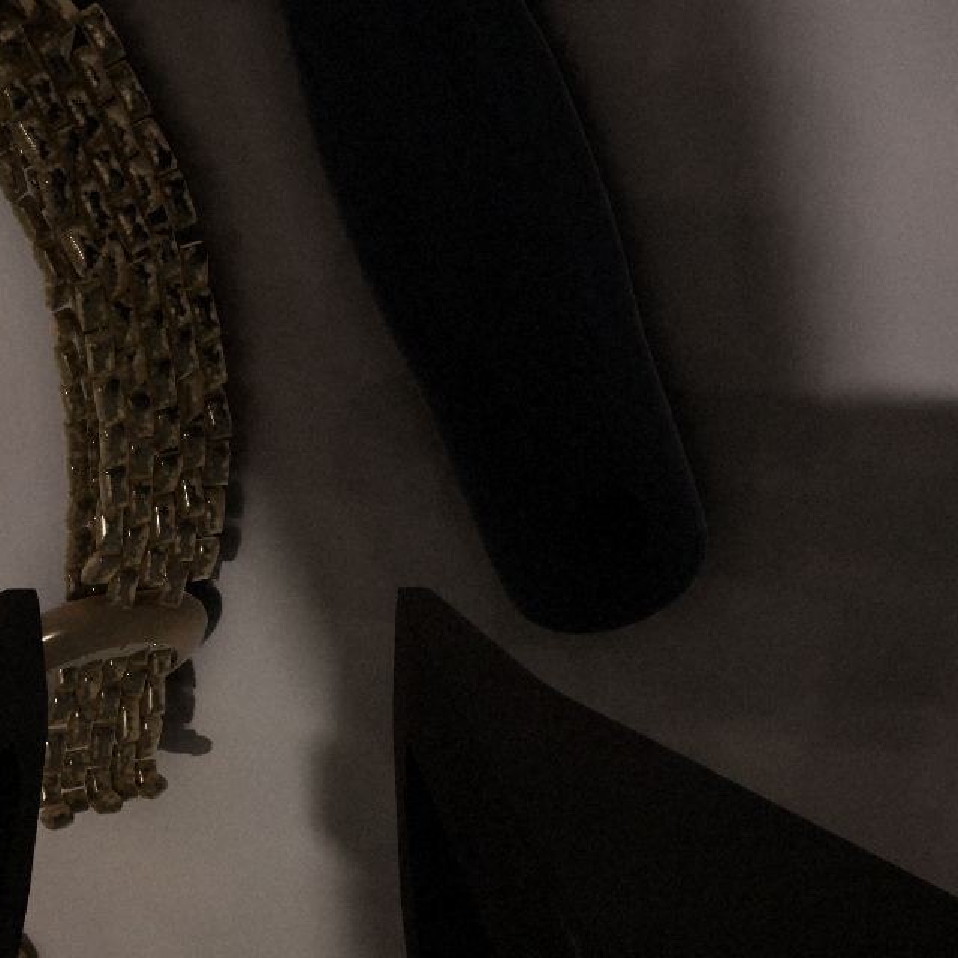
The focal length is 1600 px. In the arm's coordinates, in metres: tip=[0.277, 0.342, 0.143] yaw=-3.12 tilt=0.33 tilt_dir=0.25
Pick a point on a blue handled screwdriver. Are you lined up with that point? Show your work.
Blue handled screwdriver: at (593, 490)
Going straight down, the gripper lands at: (390, 356)
Error right in the image ≈ 0.027 m
Error up in the image ≈ 0.002 m
Image right, in the arm's axes = (cos(yaw), sin(yaw)) = (cos(-3.12), sin(-3.12)) = (-1.000, -0.022)
Image up, in the arm's axes = (-sin(yaw), cos(yaw)) = (0.022, -1.000)
Move = error right * image right + error up * image up = 0.027 * (-1.000, -0.022) + 0.002 * (0.022, -1.000) = (-0.027, -0.003) m
Target = tip + move = (0.277, 0.342) + (-0.027, -0.003) = (0.250, 0.339) m
Distance to move = sqrt((-0.027)^2 + (-0.003)^2) = 0.027 m
Lined up (within 0.02 m)? 0.027 >= 0.02, so no
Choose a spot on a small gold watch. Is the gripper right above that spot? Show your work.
Small gold watch: at (138, 608)
Going straight down, the gripper lands at: (390, 356)
Error right in the image ≈ -0.028 m
Error up in the image ≈ -0.033 m
Image right, in the arm's axes = (cos(yaw), sin(yaw)) = (cos(-3.12), sin(-3.12)) = (-1.000, -0.022)
Image up, in the arm's axes = (-sin(yaw), cos(yaw)) = (0.022, -1.000)
Move = error right * image right + error up * image up = -0.028 * (-1.000, -0.022) + (-0.033) * (0.022, -1.000) = (0.027, 0.034) m
Target = tip + move = (0.277, 0.342) + (0.027, 0.034) = (0.304, 0.376) m
Distance to move = sqrt(0.027^2 + 0.034^2) = 0.043 m
Lined up (within 0.02 m)? 0.043 >= 0.02, so no
